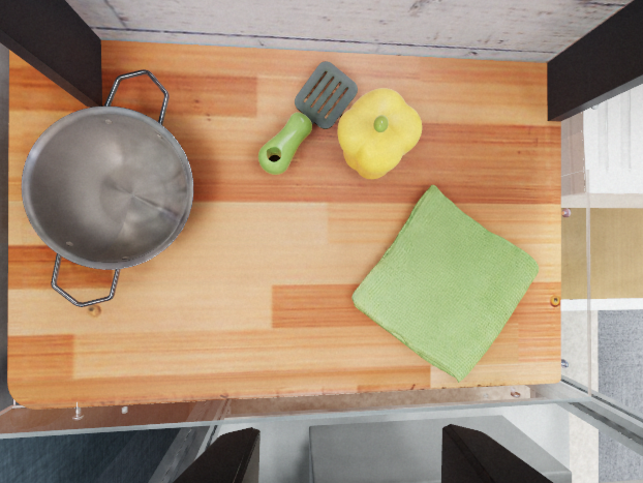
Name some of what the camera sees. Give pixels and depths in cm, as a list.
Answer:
- green cloth [440,259]: 25.1 cm
- yellow pepper [386,137]: 19.8 cm
- wok [95,177]: 23.6 cm

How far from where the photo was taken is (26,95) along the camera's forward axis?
23.5cm

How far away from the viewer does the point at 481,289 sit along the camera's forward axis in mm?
254

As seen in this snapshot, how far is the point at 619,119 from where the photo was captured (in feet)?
0.812

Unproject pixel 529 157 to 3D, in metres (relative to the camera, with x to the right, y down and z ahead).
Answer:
(0.161, -0.065, 0.264)

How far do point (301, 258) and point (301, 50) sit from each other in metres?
0.151

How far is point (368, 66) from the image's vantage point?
254 millimetres

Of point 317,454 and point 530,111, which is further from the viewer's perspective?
point 317,454

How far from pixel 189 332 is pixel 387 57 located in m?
0.247

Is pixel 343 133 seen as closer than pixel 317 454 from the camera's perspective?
Yes

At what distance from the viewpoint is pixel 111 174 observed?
0.238 meters

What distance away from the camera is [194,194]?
24.3cm

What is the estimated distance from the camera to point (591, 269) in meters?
0.353

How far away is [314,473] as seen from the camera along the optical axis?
0.461 metres

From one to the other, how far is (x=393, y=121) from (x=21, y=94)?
25.1 cm

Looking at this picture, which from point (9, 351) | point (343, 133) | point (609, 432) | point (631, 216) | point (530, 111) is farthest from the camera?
point (609, 432)

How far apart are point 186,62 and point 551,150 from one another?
0.923ft

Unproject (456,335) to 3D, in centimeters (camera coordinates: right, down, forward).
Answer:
(10.0, 7.0, 25.2)
